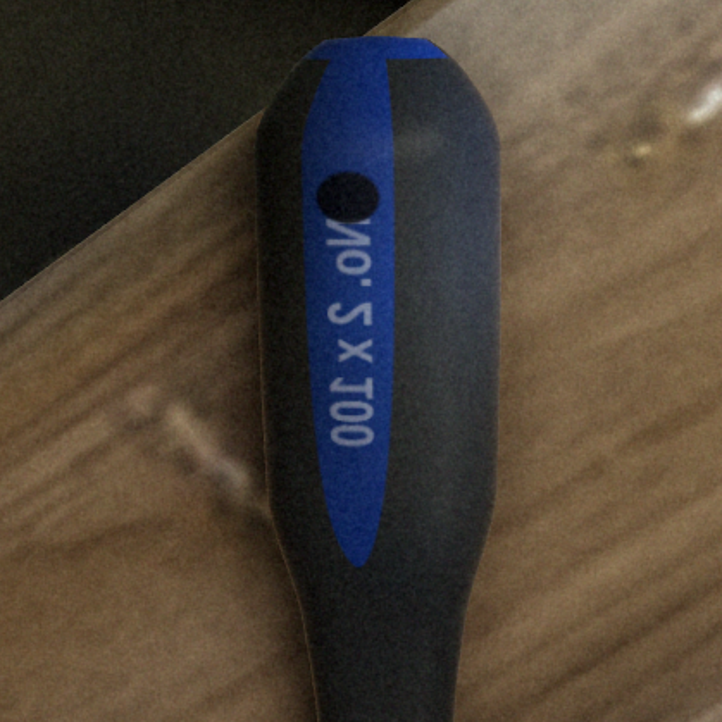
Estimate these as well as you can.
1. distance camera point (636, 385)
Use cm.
Close to 22.6 cm.
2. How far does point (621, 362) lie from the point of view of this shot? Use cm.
The depth is 22.6 cm.
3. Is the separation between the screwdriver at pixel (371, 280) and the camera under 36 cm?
Yes.
